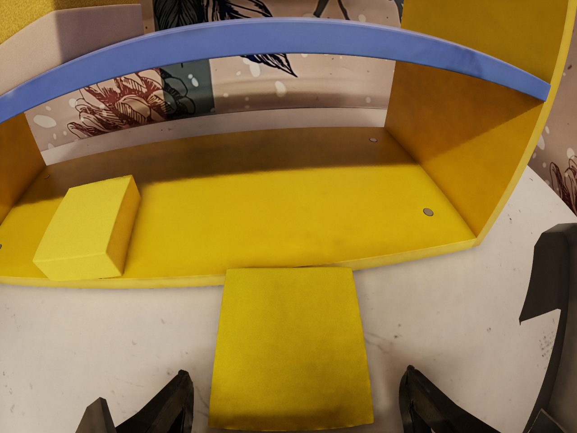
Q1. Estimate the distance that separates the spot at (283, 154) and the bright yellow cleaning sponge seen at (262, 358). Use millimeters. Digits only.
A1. 199

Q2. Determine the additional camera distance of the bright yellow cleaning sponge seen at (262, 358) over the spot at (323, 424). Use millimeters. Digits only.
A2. 21

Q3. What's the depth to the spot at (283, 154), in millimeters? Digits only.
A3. 259

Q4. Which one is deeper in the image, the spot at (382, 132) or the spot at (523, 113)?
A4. spot at (382, 132)

